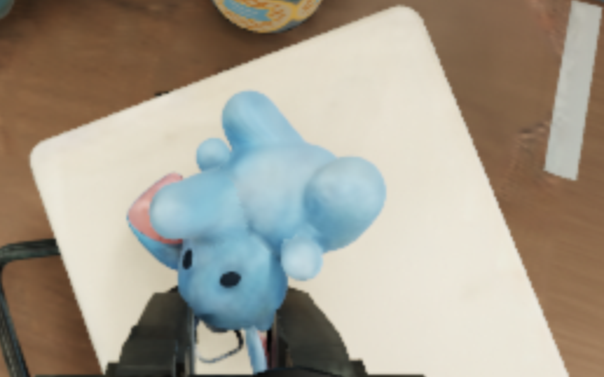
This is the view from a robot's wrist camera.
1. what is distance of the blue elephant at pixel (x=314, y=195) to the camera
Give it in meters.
0.167
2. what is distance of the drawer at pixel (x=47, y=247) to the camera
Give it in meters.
0.272
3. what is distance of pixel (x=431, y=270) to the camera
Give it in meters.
0.231
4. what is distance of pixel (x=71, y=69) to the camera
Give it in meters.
0.321
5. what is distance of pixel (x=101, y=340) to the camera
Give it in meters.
0.216
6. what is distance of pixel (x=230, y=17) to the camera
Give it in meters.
0.325
